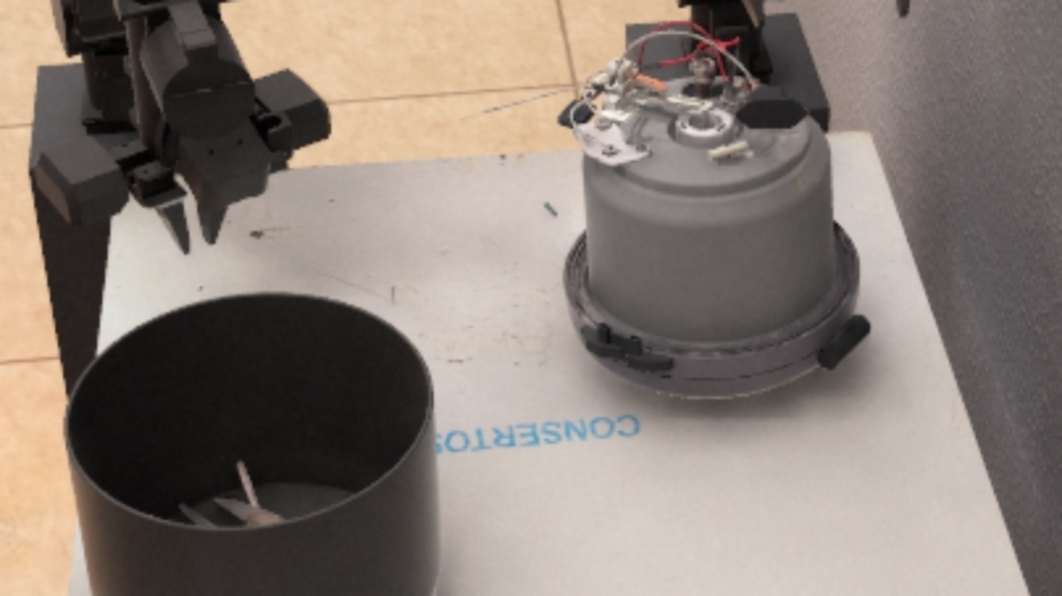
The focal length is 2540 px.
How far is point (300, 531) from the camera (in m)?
1.356
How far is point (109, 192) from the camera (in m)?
1.611
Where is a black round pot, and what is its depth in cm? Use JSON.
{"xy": [303, 361], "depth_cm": 153.7}
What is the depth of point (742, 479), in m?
1.610
